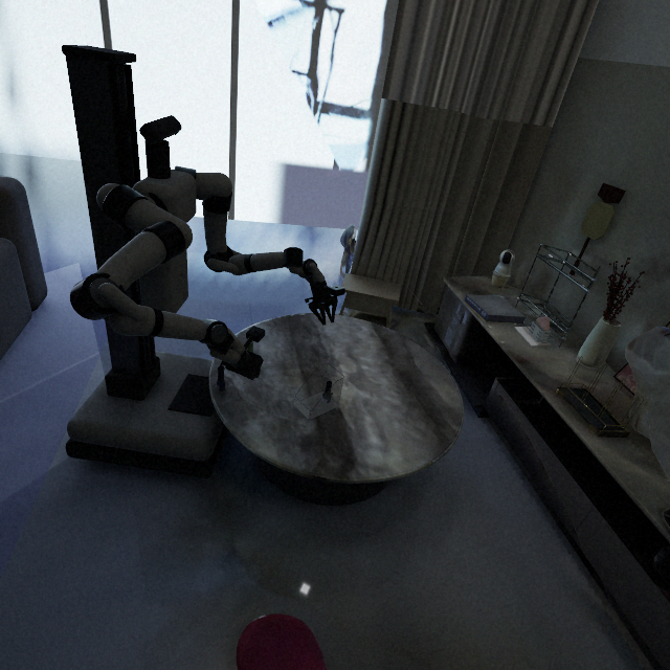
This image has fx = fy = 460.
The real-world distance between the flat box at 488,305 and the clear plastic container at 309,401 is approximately 1.06 metres.
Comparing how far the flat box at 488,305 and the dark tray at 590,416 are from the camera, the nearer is the dark tray.
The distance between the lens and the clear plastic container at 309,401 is 1.50 metres.
